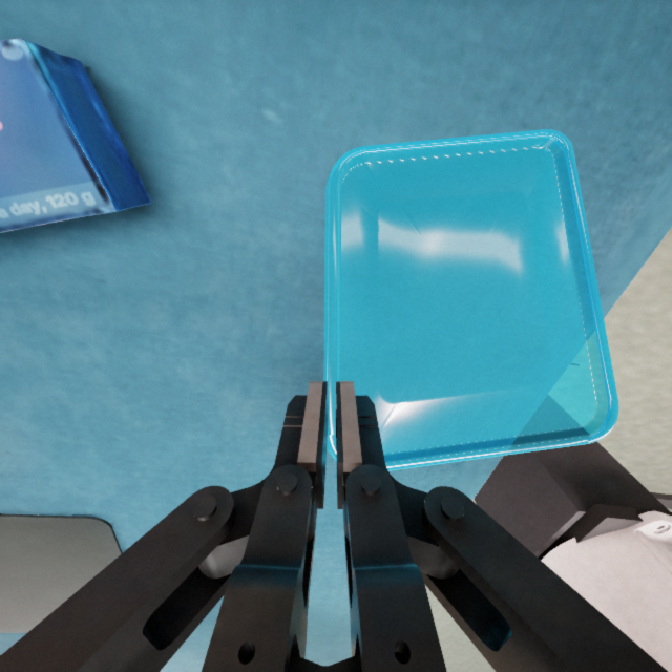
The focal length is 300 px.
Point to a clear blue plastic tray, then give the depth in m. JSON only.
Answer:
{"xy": [492, 253], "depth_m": 0.129}

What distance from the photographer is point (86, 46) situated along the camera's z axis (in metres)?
0.12

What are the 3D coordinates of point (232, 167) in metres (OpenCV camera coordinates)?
(-0.050, -0.082, 0.145)

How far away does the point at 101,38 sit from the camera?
12.1 centimetres

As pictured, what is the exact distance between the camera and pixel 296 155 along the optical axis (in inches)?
5.68

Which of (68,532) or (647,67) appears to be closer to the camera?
(647,67)

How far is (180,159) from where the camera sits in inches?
5.59

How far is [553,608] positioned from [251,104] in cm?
18.9

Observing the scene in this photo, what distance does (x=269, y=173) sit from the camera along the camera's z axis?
147mm

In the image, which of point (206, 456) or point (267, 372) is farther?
point (206, 456)

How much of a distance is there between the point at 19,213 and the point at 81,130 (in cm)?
4.1

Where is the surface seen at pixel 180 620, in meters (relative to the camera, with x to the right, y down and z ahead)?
(-0.035, 0.064, 0.067)

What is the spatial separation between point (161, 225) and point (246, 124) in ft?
0.22

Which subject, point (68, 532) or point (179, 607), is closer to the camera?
point (179, 607)

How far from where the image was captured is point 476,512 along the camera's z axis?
2.67 inches

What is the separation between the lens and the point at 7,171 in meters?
0.11

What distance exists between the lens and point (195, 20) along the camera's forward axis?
0.12 m

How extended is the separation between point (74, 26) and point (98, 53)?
0.033 ft
